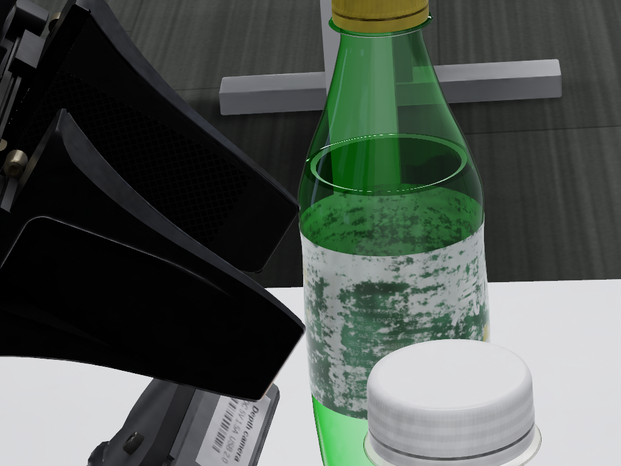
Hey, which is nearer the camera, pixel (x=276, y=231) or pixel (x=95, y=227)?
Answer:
pixel (x=95, y=227)
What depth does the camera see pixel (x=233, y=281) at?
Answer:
around 20.1 in
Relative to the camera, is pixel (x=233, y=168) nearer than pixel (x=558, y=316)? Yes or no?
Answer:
yes
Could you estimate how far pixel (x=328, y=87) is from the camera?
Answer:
around 97.1 in
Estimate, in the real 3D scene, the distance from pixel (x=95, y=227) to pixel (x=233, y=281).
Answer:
around 1.3 in
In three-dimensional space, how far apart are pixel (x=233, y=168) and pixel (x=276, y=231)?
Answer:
around 0.8 in
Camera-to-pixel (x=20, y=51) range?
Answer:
around 22.8 in
